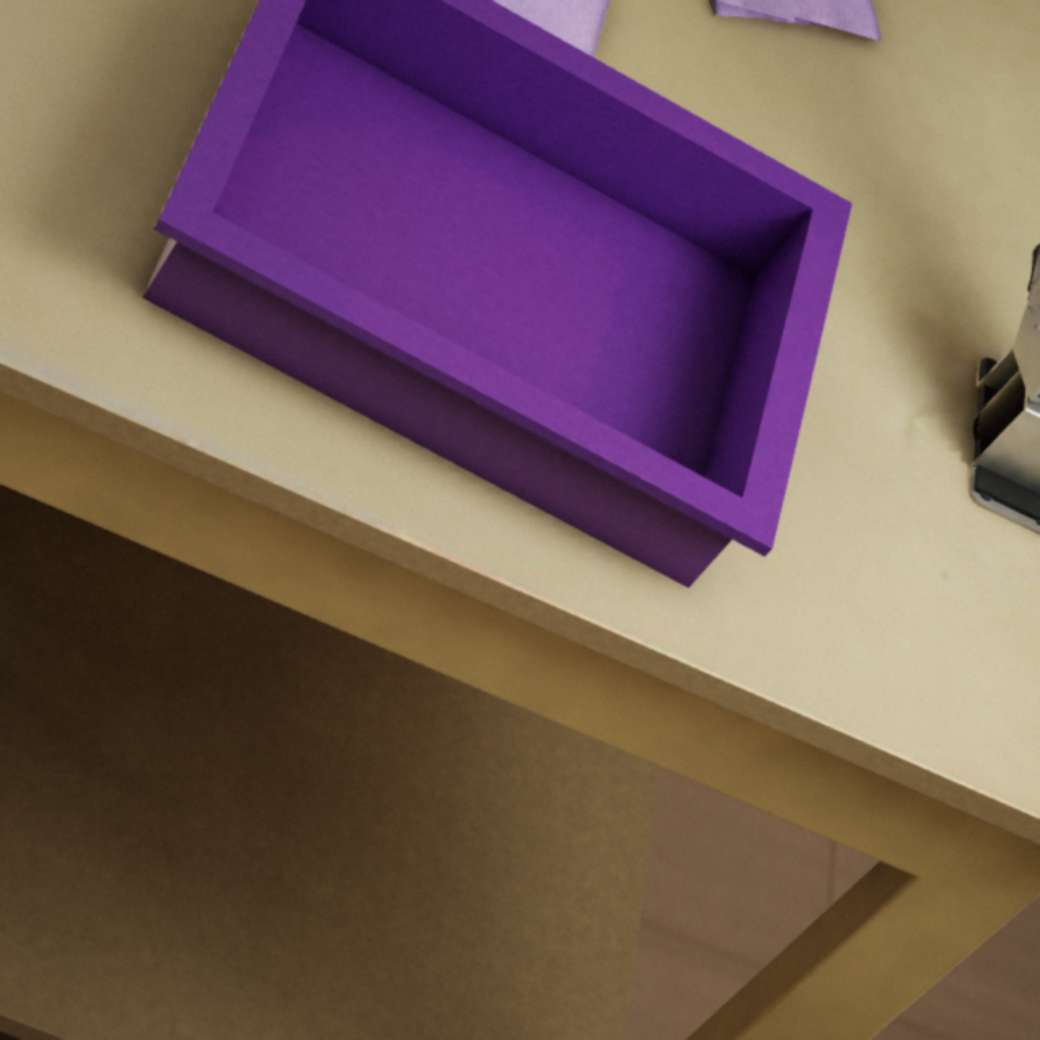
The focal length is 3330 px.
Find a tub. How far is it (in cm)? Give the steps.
Position in the image: (577, 253)
Edge pixels: (214, 94), (805, 408)
Size in the image = √((805 − 214)² + (408 − 94)²) = 669 px
Actual size ≈ 34.5 cm
Depth = focal length × actual size / size in the image = 3330 × 34.5 / 669 = 171.7 cm
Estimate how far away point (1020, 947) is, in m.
2.781
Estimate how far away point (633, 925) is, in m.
2.343
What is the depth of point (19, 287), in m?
1.621
